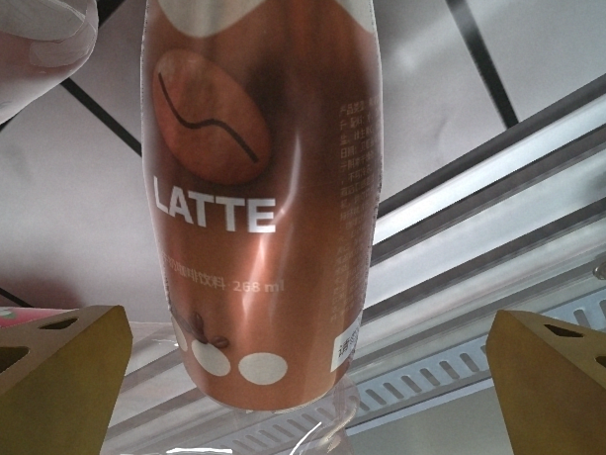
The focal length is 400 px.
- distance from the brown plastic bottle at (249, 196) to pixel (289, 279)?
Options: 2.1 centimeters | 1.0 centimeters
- 2.1 centimeters
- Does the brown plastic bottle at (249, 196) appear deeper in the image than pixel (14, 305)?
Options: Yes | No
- No
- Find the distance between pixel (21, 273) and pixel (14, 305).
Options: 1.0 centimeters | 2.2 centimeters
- 2.2 centimeters
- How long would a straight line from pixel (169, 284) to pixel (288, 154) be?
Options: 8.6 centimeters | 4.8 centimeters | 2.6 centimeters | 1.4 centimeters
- 4.8 centimeters
